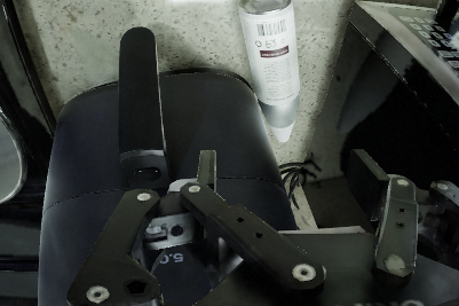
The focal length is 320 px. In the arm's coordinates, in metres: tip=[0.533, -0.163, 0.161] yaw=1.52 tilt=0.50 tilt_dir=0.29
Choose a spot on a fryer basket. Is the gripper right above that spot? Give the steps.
Fryer basket: pixel (212, 111)
Where the gripper would land: (217, 3)
Offset right in the picture ≈ -0.019 m
Offset up in the picture ≈ -0.077 m
Picture right, in the arm's axes = (cos(yaw), sin(yaw)) = (cos(1.52), sin(1.52)) = (0.051, 0.999)
Picture up, in the arm's axes = (-sin(yaw), cos(yaw)) = (-0.999, 0.051)
Move = offset right × picture right + offset up × picture up = -0.019 × (0.051, 0.999) + (-0.077) × (-0.999, 0.051) = (0.076, -0.023) m
Target = tip + move = (0.533, -0.163) + (0.076, -0.023) = (0.609, -0.186) m
Length of the move = √(0.076² + (-0.023)²) = 0.079 m
Lined up (within 0.02 m)? 0.079 ≥ 0.02, so no
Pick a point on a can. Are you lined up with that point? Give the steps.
Can: pixel (261, 12)
Where the gripper would land: (217, 3)
Offset right in the picture ≈ 0.031 m
Offset up in the picture ≈ 0.012 m (as if seen from straight overhead; perspective puts the point's pixel below the landing spot)
Picture right, in the arm's axes = (cos(yaw), sin(yaw)) = (cos(1.52), sin(1.52)) = (0.051, 0.999)
Picture up, in the arm's axes = (-sin(yaw), cos(yaw)) = (-0.999, 0.051)
Move = offset right × picture right + offset up × picture up = 0.031 × (0.051, 0.999) + 0.012 × (-0.999, 0.051) = (-0.010, 0.032) m
Target = tip + move = (0.533, -0.163) + (-0.010, 0.032) = (0.523, -0.131) m
Length of the move = √((-0.010)² + 0.032²) = 0.034 m
Lined up (within 0.02 m)? 0.034 ≥ 0.02, so no
